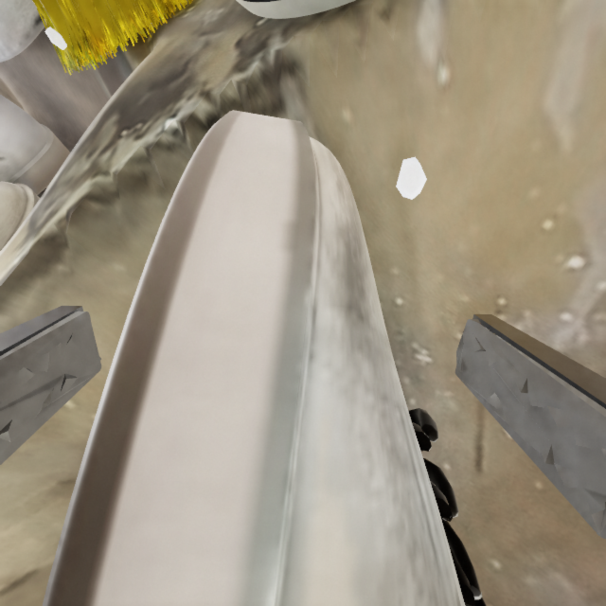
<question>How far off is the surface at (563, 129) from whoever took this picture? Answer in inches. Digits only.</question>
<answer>3.7</answer>
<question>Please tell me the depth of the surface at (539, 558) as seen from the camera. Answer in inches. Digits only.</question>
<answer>5.4</answer>
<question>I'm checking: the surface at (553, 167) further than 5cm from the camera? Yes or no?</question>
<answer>yes</answer>
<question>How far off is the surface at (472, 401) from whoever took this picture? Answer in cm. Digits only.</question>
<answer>14.6</answer>
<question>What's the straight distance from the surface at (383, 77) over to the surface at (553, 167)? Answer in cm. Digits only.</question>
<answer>6.4</answer>
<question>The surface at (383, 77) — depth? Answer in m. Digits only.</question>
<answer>0.093</answer>
